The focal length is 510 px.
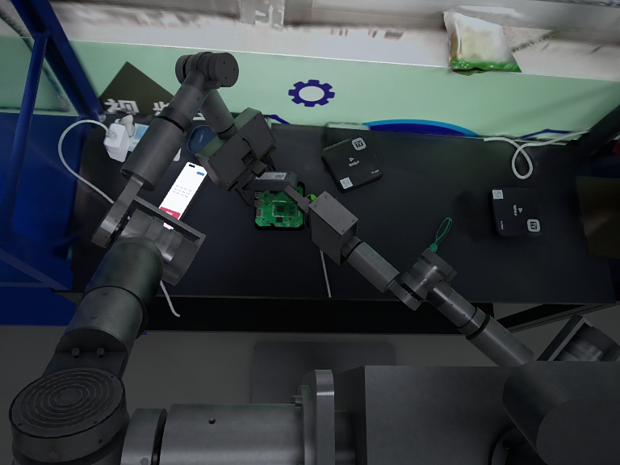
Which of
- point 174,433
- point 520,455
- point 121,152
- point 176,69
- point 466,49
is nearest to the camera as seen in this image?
point 520,455

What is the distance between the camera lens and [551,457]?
274 mm

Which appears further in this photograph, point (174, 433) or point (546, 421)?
point (174, 433)

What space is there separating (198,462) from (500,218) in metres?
0.898

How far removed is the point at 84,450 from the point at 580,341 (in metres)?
0.813

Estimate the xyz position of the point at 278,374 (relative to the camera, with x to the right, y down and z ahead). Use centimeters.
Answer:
(-10.6, 47.2, 170.0)

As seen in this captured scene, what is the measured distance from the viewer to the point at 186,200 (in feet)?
3.618

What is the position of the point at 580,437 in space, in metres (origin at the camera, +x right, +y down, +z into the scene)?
(0.143, 0.109, 0.272)

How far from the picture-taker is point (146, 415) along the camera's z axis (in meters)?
0.477

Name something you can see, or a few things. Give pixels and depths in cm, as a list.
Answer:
- black box [518, 211]: 114.8 cm
- white charger plug [119, 138]: 102.5 cm
- snack packet [475, 44]: 98.0 cm

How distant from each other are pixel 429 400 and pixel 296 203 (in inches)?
24.32

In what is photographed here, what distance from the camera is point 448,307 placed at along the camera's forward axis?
0.892 metres

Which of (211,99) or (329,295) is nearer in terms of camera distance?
(211,99)

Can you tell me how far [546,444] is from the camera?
0.272 metres

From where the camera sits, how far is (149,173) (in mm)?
789

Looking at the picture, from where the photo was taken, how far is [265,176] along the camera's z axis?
1057 mm

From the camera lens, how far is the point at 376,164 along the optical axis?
3.759ft

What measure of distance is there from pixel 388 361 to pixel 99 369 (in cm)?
137.7
